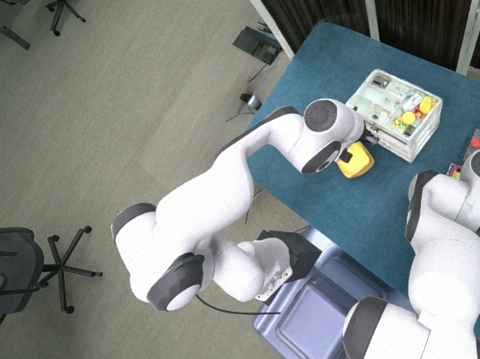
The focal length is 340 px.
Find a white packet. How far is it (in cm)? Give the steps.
Location: (417, 99)
Edges: (404, 110), (418, 95)
Size in the image = √((418 − 404)² + (110 − 95)²) = 21 px
Real size ≈ 5.5 cm
Depth = focal length × real size / size in the image = 340 × 5.5 / 21 = 89.0 cm
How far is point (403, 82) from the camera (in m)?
1.00
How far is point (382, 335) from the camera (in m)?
0.48
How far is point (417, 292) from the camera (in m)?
0.49
